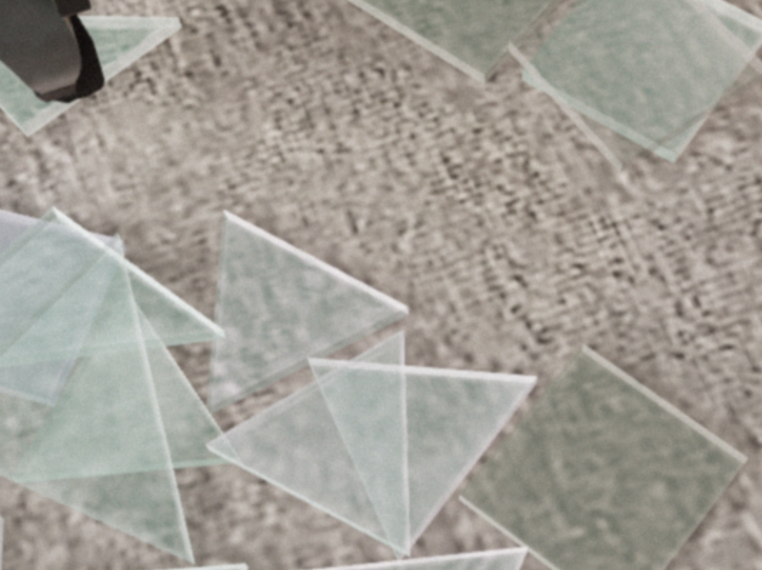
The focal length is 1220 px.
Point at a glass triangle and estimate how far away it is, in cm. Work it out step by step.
Location: (105, 436)
Edges: (14, 333), (180, 500)
Apparent span = √((180 − 14)² + (500 − 333)²) = 235 px
Physical span ≈ 5.9 cm
Depth = focal length × physical span / apparent span = 1220 × 5.9 / 235 = 30.6 cm
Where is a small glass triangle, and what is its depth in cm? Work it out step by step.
Location: (313, 457)
Edges: (208, 448), (407, 443)
Apparent span = √((407 − 208)² + (448 − 443)²) = 199 px
Physical span ≈ 4.9 cm
Depth = focal length × physical span / apparent span = 1220 × 4.9 / 199 = 30.0 cm
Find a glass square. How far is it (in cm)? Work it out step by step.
Location: (611, 455)
Edges: (521, 417), (686, 541)
Apparent span = √((686 − 521)² + (541 − 417)²) = 206 px
Physical span ≈ 4.9 cm
Depth = focal length × physical span / apparent span = 1220 × 4.9 / 206 = 29.0 cm
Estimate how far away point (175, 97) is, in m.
0.350
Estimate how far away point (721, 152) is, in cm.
33.0
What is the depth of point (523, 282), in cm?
32.0
